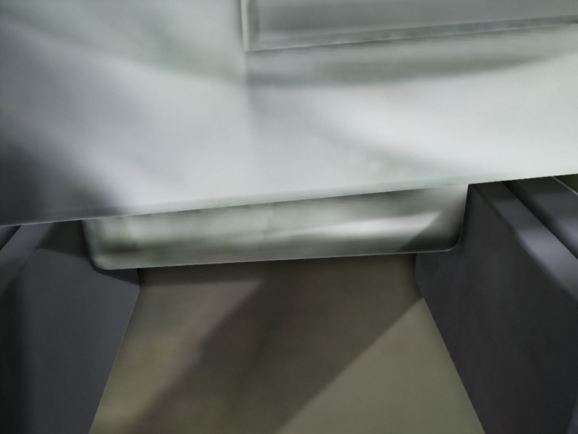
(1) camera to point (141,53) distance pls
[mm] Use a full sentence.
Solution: The camera sees point (141,53) at a depth of 31 mm.
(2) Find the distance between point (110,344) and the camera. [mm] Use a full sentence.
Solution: Seen from the camera, point (110,344) lies at a depth of 65 mm.
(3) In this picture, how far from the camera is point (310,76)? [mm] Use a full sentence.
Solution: The camera sees point (310,76) at a depth of 34 mm.
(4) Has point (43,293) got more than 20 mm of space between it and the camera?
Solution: yes
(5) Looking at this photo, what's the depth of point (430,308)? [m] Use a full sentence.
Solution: From the lens, point (430,308) is about 0.073 m away.
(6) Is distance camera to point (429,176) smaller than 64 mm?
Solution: yes
